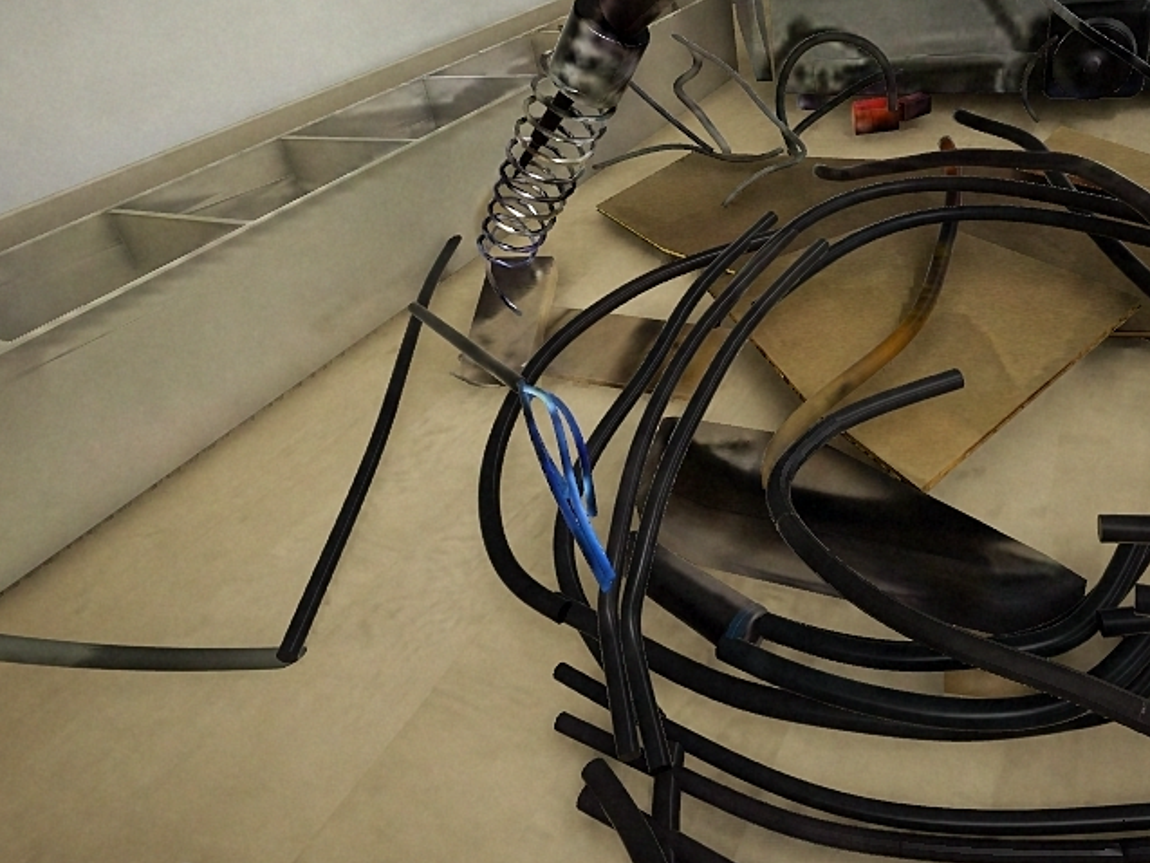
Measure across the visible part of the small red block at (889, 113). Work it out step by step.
Actual span ~ 5.1 cm
Endpoints: (852, 119), (931, 108)
Apparent span = sqrt((931 - 852)**2 + (119 - 108)**2) = 80 px
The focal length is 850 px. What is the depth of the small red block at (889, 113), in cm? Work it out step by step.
Depth = focal length * actual span / apparent span = 850 * 5.1 / 80 = 54.2 cm
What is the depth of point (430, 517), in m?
0.28
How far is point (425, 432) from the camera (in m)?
0.33
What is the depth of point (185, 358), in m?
0.32
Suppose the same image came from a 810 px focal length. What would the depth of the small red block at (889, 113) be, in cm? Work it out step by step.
Depth = focal length * actual span / apparent span = 810 * 5.1 / 80 = 51.6 cm
